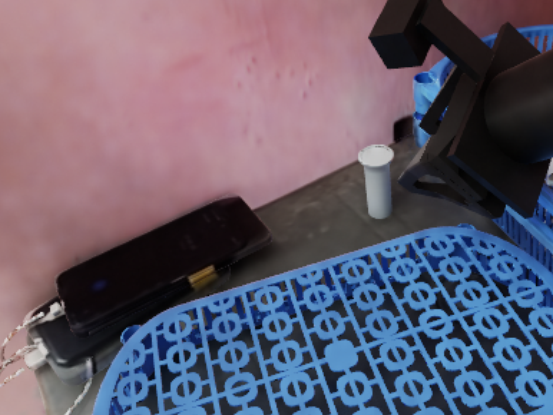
Input: Is it more than 0.3 metres from the camera to the black phone at pixel 182,238? Yes or no?
Output: Yes
Input: Is it more than 0.71 metres from the camera to point 219,215? Yes or no?
Output: No
Input: Is it more than 0.2 metres from the camera to point 58,359? Yes or no?
Output: Yes
Input: Is it more than 1.1 metres from the camera to point 118,281? Yes or no?
Output: No
Input: Is it more than 0.4 metres from the camera to point 39,342? Yes or no?
Output: Yes
